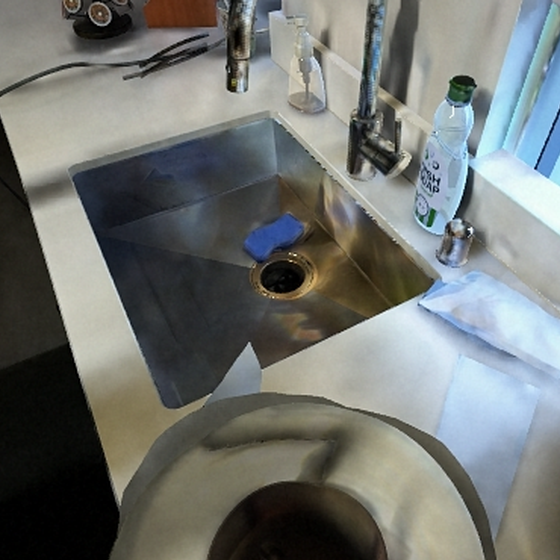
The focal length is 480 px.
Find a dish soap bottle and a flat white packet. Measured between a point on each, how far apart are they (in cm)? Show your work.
Dish soap bottle: pixel (442, 159), depth: about 66.2 cm
Flat white packet: pixel (521, 326), depth: about 60.6 cm
Difference in the image plane: about 24.1 cm
Depth difference = 66.2 - 60.6 = 5.6 cm
Straight-line distance = sqrt(difference in the image plane^2 + depth difference^2) = sqrt(24.1^2 + 5.6^2) = 24.7 cm
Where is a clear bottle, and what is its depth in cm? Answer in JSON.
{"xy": [314, 94], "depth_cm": 95.6}
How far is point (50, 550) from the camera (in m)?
1.25
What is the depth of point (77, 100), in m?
1.01
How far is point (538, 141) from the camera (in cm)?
72.5
